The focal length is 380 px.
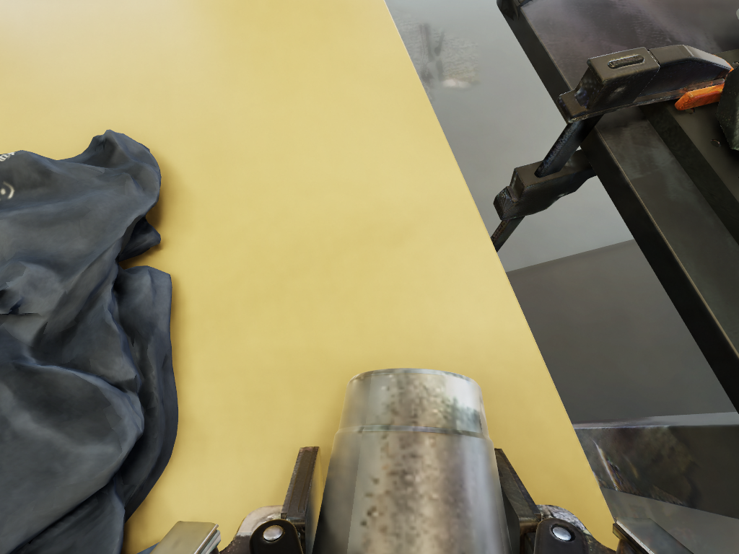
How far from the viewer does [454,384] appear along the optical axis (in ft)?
0.384

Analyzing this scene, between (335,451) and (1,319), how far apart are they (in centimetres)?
16.3

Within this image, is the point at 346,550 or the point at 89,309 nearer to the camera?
the point at 346,550

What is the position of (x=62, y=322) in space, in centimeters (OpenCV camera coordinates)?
(-13.6, 2.0, 16.8)

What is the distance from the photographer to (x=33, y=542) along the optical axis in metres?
0.140

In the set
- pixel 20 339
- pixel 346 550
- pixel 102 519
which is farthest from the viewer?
pixel 20 339

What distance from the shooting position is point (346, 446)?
4.44 inches

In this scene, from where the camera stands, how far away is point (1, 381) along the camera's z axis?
152 mm

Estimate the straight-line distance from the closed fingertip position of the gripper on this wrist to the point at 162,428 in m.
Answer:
0.100

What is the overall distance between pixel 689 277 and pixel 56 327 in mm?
308

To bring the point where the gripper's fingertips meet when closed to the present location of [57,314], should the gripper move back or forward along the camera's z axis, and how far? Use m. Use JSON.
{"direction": "forward", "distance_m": 0.022}

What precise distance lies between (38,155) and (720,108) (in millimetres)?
374

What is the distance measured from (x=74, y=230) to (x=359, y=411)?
0.164 m

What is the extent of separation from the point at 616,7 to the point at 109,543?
0.429 m

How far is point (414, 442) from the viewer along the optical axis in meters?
0.104

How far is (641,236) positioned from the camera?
8.73 inches

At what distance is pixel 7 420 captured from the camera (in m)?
0.146

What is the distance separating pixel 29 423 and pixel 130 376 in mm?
37

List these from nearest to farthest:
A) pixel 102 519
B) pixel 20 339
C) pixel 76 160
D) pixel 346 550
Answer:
pixel 346 550
pixel 102 519
pixel 20 339
pixel 76 160

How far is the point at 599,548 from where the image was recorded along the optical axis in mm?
96

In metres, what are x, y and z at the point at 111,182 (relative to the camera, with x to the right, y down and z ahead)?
(-0.132, -0.048, 0.193)

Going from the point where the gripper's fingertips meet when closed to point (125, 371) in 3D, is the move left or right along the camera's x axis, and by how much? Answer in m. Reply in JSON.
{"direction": "left", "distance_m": 0.114}

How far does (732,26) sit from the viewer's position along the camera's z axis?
271 millimetres

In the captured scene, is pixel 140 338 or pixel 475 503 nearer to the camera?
pixel 475 503

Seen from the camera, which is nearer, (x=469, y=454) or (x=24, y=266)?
(x=469, y=454)

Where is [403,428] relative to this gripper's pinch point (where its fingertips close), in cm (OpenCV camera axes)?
(-0.2, -2.8, -3.8)

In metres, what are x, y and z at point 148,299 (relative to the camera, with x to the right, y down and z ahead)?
(-0.103, 0.011, 0.177)
